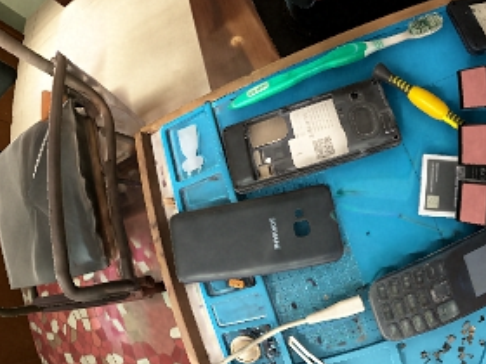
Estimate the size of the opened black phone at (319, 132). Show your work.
Physical span ~ 12.1 cm
Edges: (227, 163), (391, 109)
Span in the image = sqrt((391 - 227)**2 + (163 - 109)**2) = 173 px
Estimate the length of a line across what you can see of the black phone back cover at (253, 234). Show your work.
Physical span ~ 5.4 cm
Edges: (247, 199), (262, 275)
Span in the image = sqrt((262 - 247)**2 + (275 - 199)**2) = 77 px
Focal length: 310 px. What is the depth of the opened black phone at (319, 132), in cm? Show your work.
Distance from the camera = focal length * physical span / span in the image = 310 * 12.1 / 173 = 21.7 cm
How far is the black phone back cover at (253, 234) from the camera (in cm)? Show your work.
Distance from the camera = focal length * physical span / span in the image = 310 * 5.4 / 77 = 21.7 cm
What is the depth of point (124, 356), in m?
1.00
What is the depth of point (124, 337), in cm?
102.6
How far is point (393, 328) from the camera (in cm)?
16.1
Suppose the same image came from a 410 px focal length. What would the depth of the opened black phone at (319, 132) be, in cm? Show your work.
Distance from the camera = focal length * physical span / span in the image = 410 * 12.1 / 173 = 28.7 cm
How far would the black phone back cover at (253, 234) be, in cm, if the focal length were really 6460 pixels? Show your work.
Distance from the camera = focal length * physical span / span in the image = 6460 * 5.4 / 77 = 453.0 cm
